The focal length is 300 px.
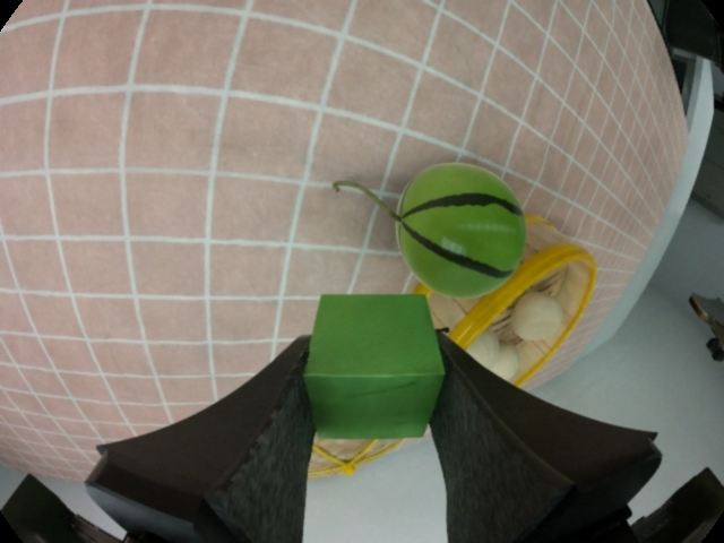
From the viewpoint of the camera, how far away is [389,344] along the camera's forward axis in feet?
0.247

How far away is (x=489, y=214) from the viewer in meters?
0.124

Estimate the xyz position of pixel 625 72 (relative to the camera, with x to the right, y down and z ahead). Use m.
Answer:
(0.294, -0.222, 0.187)

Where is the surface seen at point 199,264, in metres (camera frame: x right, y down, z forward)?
(-0.092, -0.004, 0.152)

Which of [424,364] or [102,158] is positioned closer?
[424,364]

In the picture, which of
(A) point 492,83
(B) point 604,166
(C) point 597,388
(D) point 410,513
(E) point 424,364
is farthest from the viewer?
(C) point 597,388

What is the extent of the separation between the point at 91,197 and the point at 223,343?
0.423 feet

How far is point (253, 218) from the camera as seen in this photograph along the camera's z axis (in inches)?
5.96

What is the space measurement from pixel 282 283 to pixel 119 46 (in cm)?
16.3

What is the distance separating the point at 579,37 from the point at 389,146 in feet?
0.697

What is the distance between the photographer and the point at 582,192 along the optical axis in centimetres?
26.2

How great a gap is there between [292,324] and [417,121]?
155mm

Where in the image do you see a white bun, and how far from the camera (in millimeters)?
(529, 324), 239 millimeters

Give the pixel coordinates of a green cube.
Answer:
[355,369]

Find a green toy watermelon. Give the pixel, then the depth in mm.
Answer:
(434, 231), 131 mm

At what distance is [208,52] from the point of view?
9.5 cm

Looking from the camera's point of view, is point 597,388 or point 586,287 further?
point 597,388

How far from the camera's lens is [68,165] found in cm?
8.8

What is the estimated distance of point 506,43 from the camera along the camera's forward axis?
14.0 cm

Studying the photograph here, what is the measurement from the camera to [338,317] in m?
0.085
